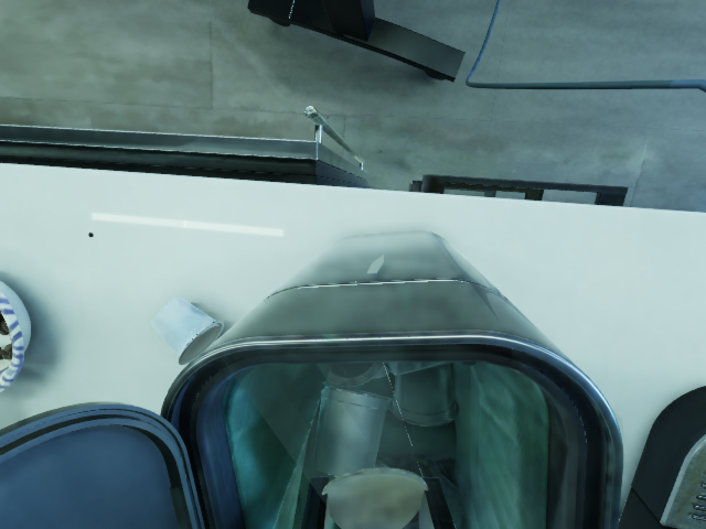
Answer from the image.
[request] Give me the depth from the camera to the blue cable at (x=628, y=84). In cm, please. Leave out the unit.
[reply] 38.5
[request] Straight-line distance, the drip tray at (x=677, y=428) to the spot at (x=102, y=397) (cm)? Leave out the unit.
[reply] 55.1
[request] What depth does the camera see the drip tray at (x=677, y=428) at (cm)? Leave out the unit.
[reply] 27.3
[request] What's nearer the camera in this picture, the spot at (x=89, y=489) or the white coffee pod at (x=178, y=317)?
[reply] spot at (x=89, y=489)
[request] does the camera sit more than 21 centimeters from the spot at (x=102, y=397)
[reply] Yep.
